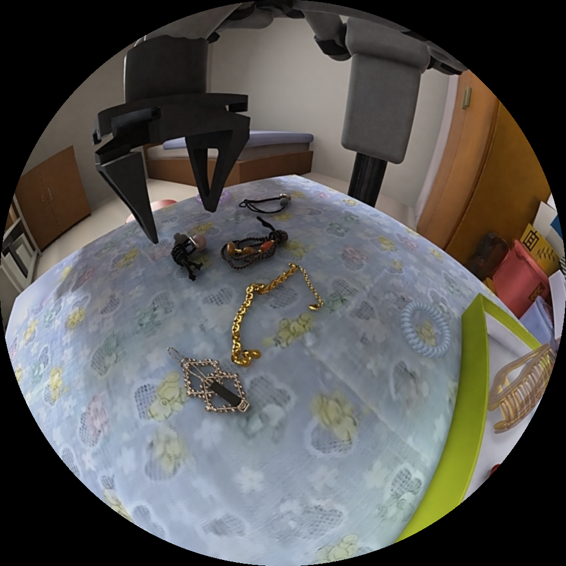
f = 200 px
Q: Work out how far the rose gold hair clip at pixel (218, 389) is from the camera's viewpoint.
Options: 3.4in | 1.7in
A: 3.4in
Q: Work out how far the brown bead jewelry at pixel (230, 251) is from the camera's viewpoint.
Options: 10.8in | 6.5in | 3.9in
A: 6.5in
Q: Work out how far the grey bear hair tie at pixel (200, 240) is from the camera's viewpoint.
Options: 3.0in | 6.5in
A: 6.5in
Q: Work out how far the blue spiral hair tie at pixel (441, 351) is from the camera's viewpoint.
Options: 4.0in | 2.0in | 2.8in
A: 4.0in
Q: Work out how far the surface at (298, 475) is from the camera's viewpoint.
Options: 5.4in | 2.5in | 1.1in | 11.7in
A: 2.5in
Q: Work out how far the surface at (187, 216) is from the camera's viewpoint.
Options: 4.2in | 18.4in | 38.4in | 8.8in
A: 8.8in
